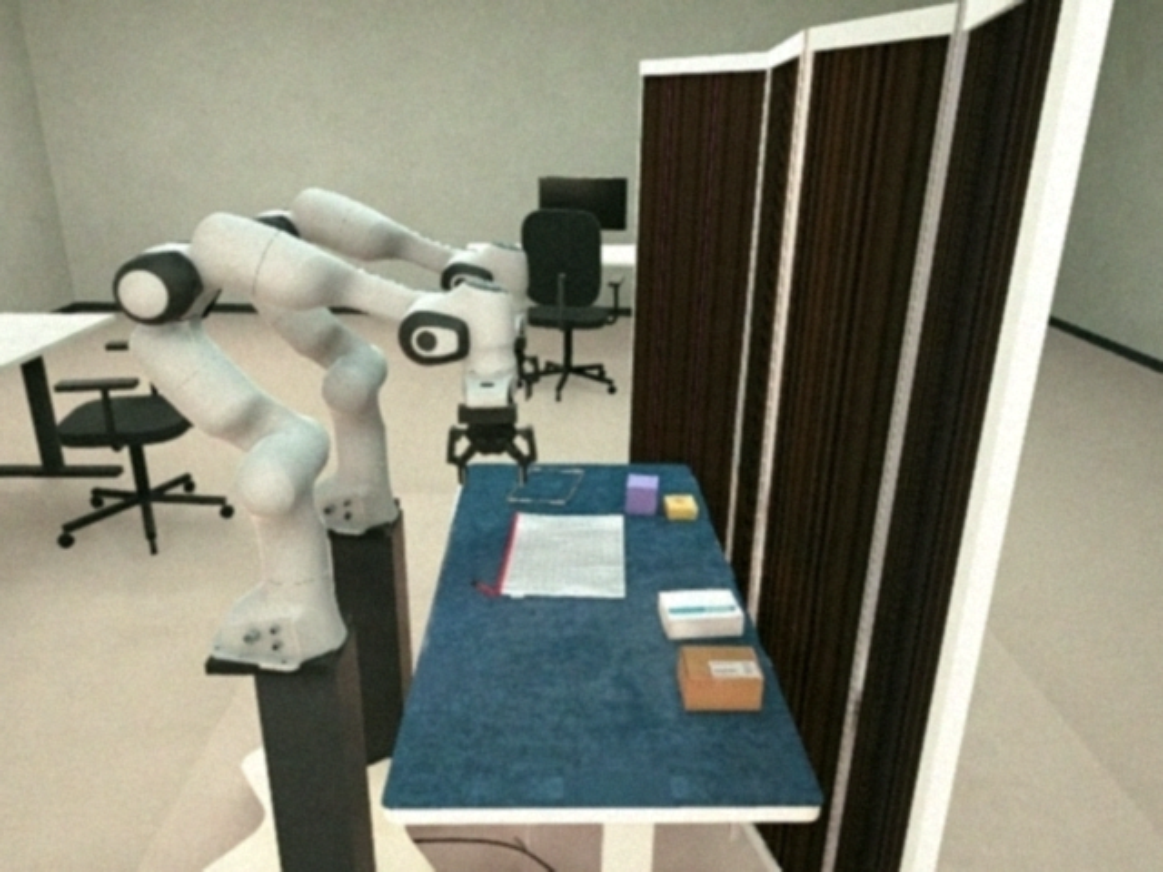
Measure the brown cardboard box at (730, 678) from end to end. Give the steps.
True size ≈ 13.7 cm
Edges: (678, 678), (762, 678)
Apparent size = 762 - 678 = 84 px
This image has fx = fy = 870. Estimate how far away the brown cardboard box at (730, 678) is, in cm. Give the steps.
Depth = focal length × true size / apparent size = 870 × 13.7 / 84 = 141.9 cm
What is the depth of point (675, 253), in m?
2.398
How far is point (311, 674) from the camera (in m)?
1.456
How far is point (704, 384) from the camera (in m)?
2.395
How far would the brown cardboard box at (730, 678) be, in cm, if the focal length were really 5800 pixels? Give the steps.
Depth = focal length × true size / apparent size = 5800 × 13.7 / 84 = 946.0 cm
